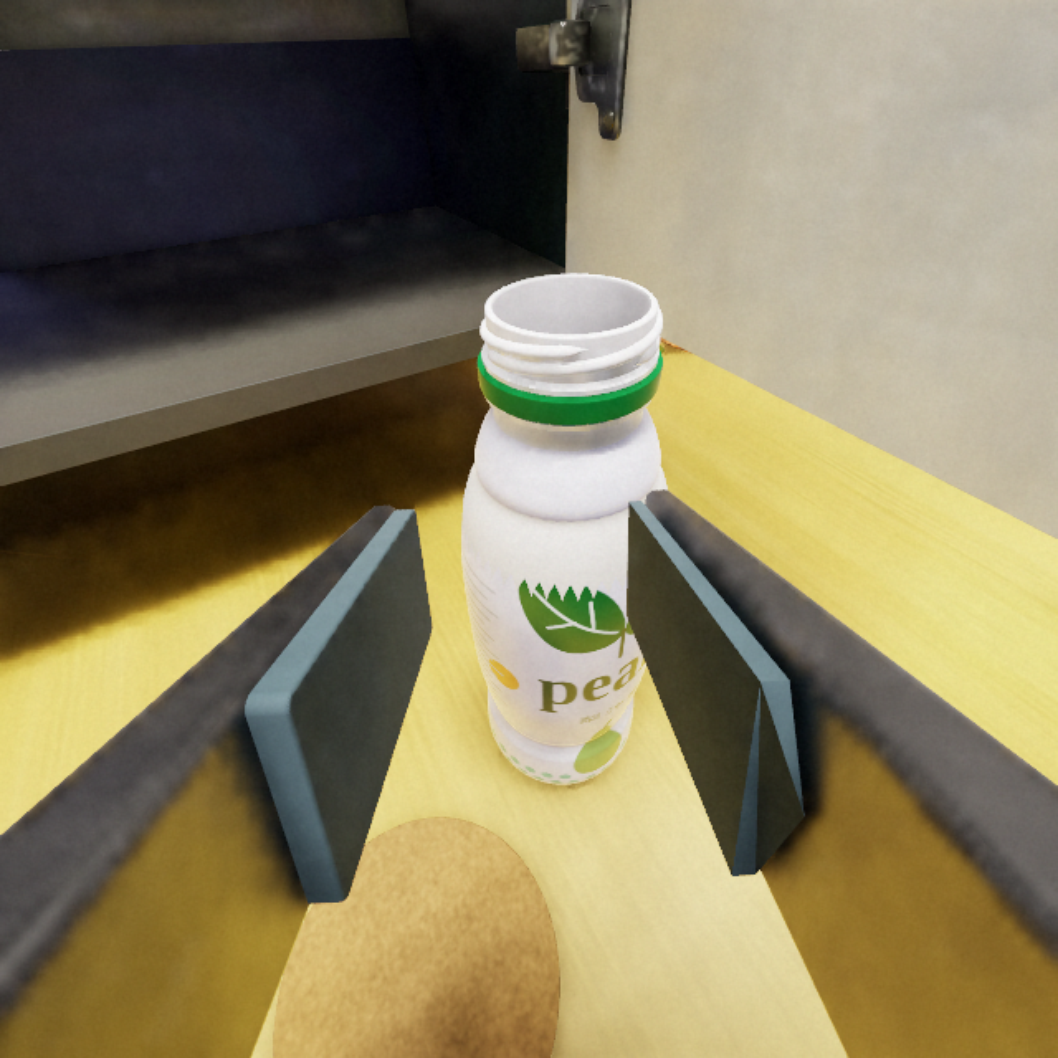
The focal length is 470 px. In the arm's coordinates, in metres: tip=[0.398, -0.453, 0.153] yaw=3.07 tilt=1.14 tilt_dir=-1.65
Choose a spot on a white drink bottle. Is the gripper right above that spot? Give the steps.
White drink bottle: pixel (574, 675)
Going straight down, the gripper lands at: (541, 833)
Error right in the image ≈ 0.013 m
Error up in the image ≈ 0.017 m
Image right, in the arm's axes = (cos(yaw), sin(yaw)) = (cos(3.07), sin(3.07)) = (-0.997, 0.072)
Image up, in the arm's axes = (-sin(yaw), cos(yaw)) = (-0.072, -0.997)
Move = error right · image right + error up · image up = 0.013 · (-0.997, 0.072) + 0.017 · (-0.072, -0.997) = (-0.014, -0.016) m
Target = tip + move = (0.398, -0.453) + (-0.014, -0.016) = (0.384, -0.469) m
Length of the move = √((-0.014)² + (-0.016)²) = 0.021 m
Lined up (within 0.02 m)? 0.021 ≥ 0.02, so no
